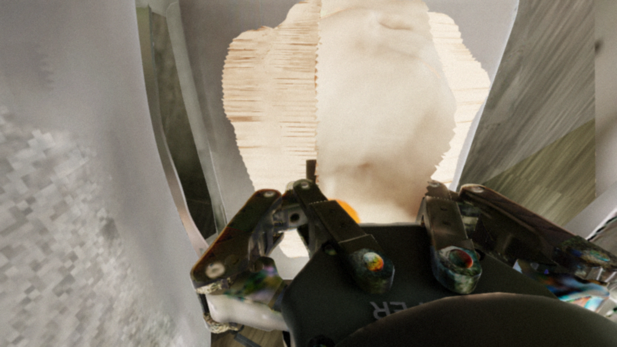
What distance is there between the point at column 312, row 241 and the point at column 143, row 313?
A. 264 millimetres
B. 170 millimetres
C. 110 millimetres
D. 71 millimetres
B
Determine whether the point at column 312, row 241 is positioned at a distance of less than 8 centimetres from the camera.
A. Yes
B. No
B
